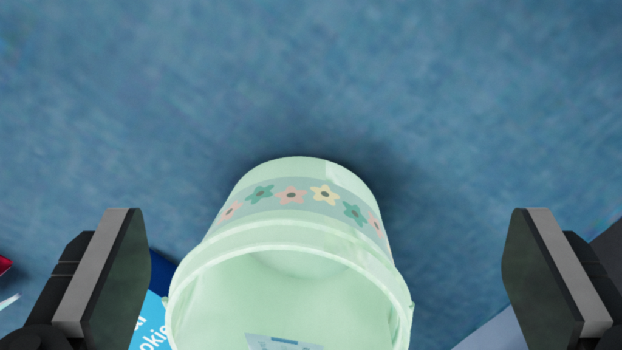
1. Estimate how far the spot at pixel (260,174) sits to the left or right of the gripper tips. [m]
left by 0.038 m
2. How close are the fingertips to the spot at pixel (47,123), distance-wise? [m]
~0.334 m
3. right of the claw: the spot at pixel (147,32)? Write 1 for yes and 0 for no.
0
4. How far forward, along the gripper's axis, is the spot at pixel (147,32) from the tips of the jaws? [m]
~0.250 m
